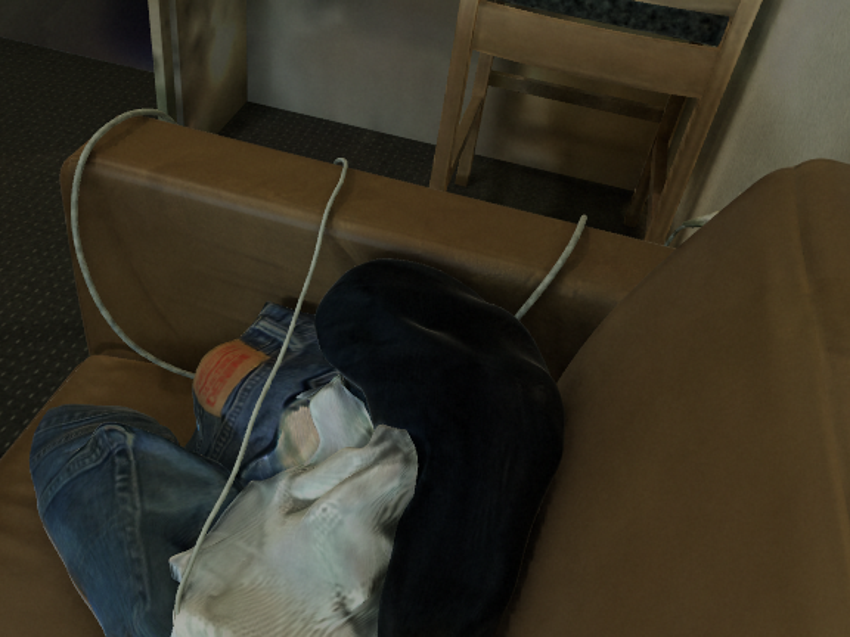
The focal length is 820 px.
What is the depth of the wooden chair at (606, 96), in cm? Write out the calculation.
Physical size ≈ 46.5 cm
Endpoints: (451, 58), (711, 122)
Size in pixels = √((711 − 451)² + (122 − 58)²) = 268 px
Distance from the camera = focal length × physical size / size in pixels = 820 × 46.5 / 268 = 142.3 cm
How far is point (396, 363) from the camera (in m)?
0.638
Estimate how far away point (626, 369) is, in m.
0.590
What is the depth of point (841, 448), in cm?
38.2
